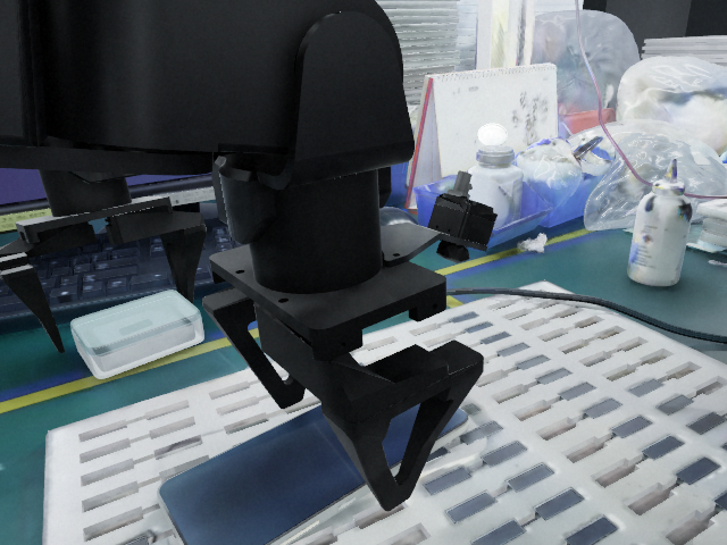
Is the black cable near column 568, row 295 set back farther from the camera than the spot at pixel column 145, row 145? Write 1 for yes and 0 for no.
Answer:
1
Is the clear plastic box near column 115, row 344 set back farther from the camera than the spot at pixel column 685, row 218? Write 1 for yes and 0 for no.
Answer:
0
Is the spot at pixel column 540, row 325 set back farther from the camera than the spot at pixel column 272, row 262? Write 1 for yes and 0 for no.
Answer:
1
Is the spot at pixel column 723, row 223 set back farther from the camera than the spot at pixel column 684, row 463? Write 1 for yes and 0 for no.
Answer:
1
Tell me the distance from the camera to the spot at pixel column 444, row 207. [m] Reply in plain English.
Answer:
Along the camera's viewing axis, the spot at pixel column 444, row 207 is 0.282 meters out.
